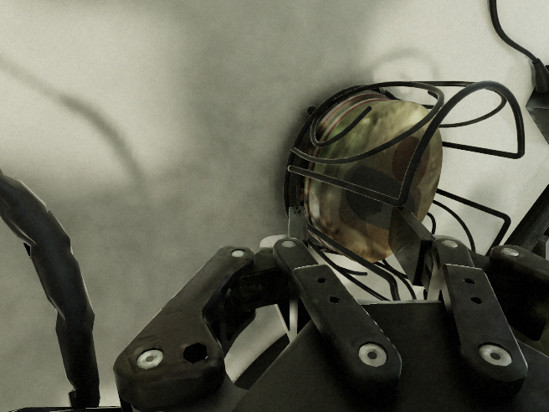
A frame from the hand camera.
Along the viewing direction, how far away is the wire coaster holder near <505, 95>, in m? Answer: Around 0.151m
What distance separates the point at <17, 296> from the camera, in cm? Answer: Around 14.3cm
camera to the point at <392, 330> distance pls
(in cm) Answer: Around 8.4cm
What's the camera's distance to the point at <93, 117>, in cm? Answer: Around 13.7cm
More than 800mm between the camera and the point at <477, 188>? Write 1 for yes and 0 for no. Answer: 0
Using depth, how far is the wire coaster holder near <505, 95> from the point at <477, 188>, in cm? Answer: Around 22.0cm
